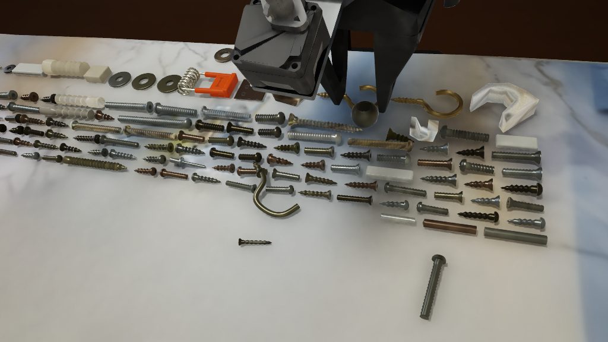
Q1. For the metal ball knob and the grey washer at (125, 75), which is farther from the camera?
(A) the grey washer
(B) the metal ball knob
A1. A

Q2. Estimate the distance from the camera to the screw at (281, 120).
(A) 23 in
(B) 11 in
A2. B

Q3. distance from camera to the dark grey screw at (426, 307)?
(A) 8 in
(B) 15 in
(C) 11 in
A3. A

Q4. Where along the depth axis is the white plastic clip at (518, 99), counting from the camera?
(A) 18 in
(B) 10 in
A4. B

